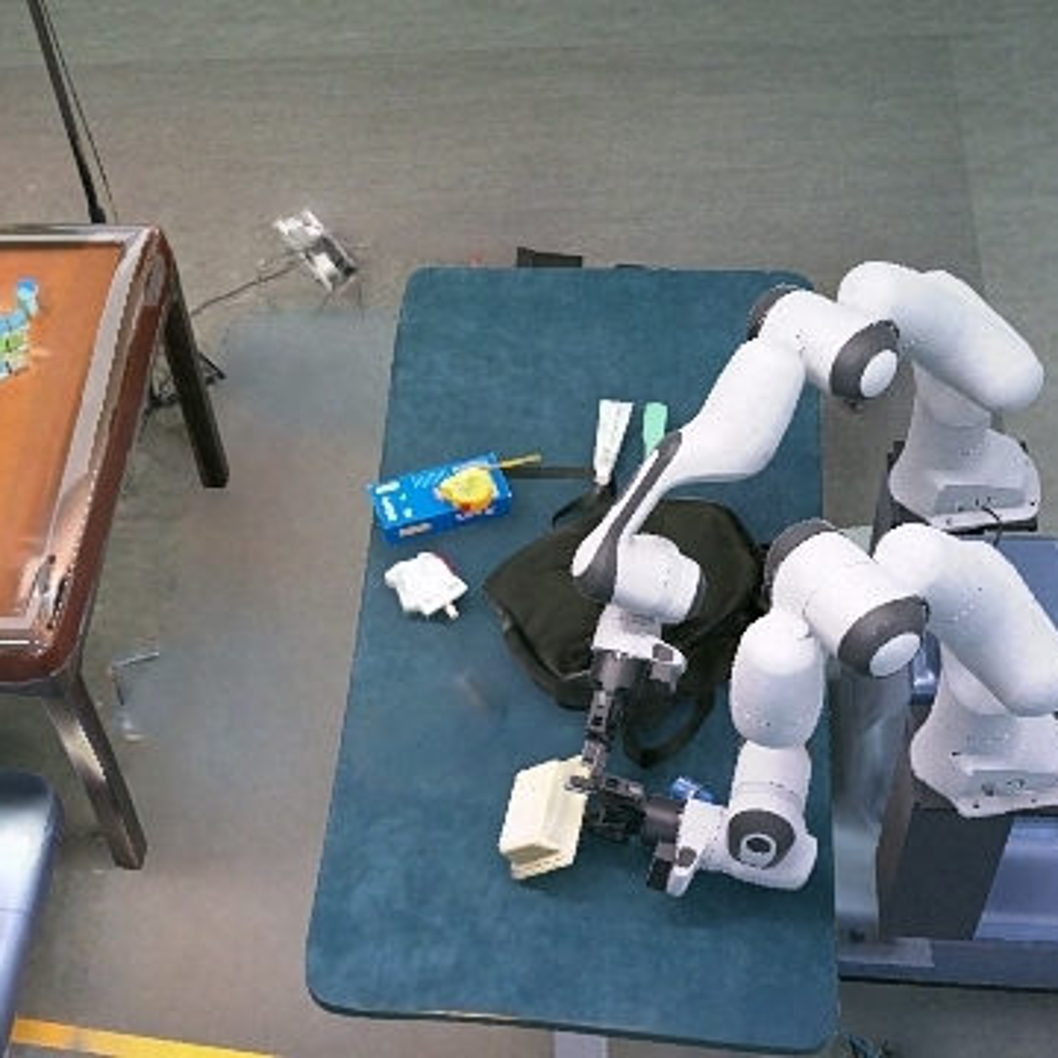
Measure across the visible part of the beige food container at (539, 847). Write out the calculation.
True span ≈ 16.3 cm
Edge pixels: (531, 875), (555, 761)
Span in pixels = √((555 - 531)² + (875 - 761)²) = 116 px
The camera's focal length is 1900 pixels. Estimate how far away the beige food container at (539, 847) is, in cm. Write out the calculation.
Depth = focal length · true span / span in pixels = 1900 · 16.3 / 116 = 267.0 cm
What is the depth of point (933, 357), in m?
2.637
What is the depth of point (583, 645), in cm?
288.9
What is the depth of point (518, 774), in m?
2.747
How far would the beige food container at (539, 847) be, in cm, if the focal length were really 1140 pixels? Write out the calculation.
Depth = focal length · true span / span in pixels = 1140 · 16.3 / 116 = 160.2 cm
